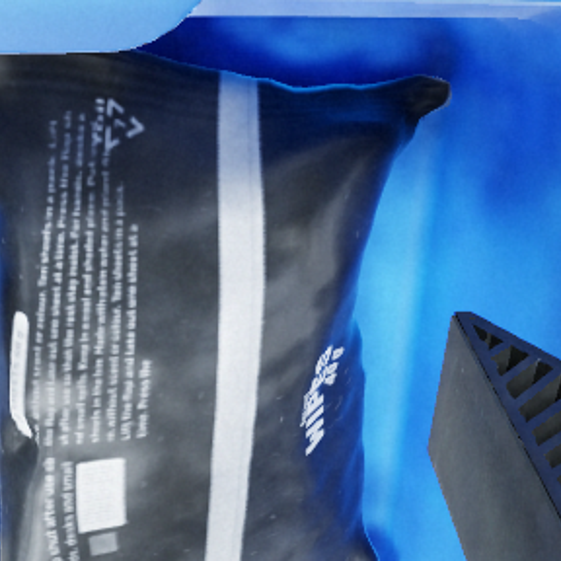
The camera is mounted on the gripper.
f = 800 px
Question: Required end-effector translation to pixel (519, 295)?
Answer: right: 60 mm, then up: 1 mm, then forward: 11 mm

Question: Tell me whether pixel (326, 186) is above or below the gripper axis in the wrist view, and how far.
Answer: up: 20 mm

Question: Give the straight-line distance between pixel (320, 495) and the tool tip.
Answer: around 57 mm

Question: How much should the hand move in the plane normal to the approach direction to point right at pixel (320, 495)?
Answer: right: 29 mm, then down: 48 mm

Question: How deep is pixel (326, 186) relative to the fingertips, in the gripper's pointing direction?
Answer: around 15 mm

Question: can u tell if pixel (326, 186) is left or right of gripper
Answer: right

